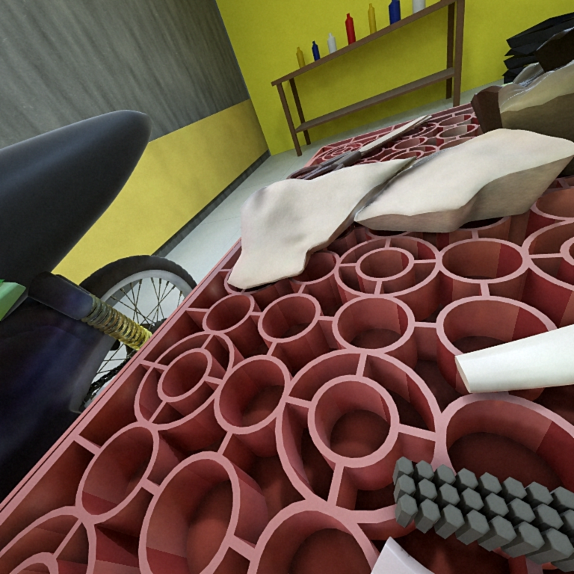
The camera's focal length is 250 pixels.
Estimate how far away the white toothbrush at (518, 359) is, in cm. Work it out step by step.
True size: about 1.2 cm
Edge pixels: (514, 341), (526, 389)
Apparent size = sqrt((526 - 514)^2 + (389 - 341)^2) = 49 px
Distance = focal length * true size / apparent size = 250 * 1.2 / 49 = 6.1 cm
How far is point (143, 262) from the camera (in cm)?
71.5
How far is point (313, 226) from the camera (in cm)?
14.3
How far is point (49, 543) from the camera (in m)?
0.085
